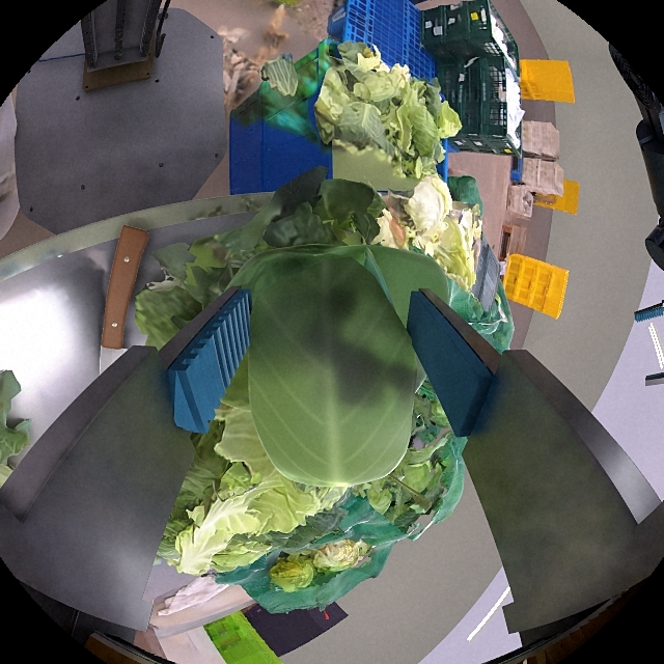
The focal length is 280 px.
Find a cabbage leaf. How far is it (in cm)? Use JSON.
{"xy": [350, 338], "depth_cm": 8.2}
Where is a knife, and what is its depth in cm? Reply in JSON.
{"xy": [116, 308], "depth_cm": 18.2}
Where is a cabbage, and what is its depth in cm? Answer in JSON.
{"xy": [301, 576], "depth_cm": 50.7}
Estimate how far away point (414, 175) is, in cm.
69.0
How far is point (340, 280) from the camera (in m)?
0.08
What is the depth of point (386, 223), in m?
0.31
